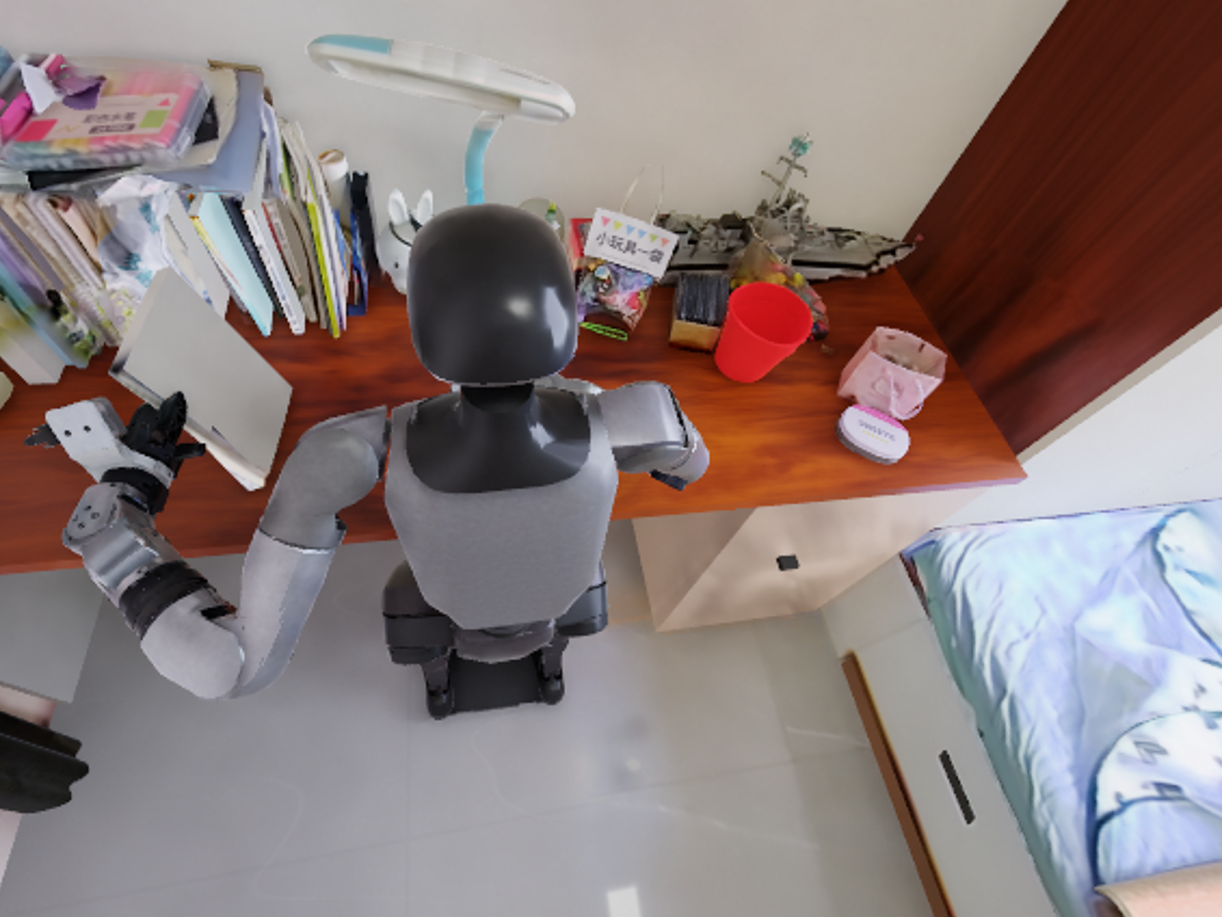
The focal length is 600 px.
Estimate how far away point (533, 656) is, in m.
1.426
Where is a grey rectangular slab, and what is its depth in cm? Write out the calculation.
Location: (249, 388)
Edge pixels: (134, 316), (280, 436)
Apparent span = √((280 − 134)² + (436 − 316)²) = 189 px
Physical span ≈ 23.0 cm
Distance from the camera = focal length × physical span / apparent span = 600 × 23.0 / 189 = 73.0 cm
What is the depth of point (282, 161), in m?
0.803
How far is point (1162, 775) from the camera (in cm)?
101.1
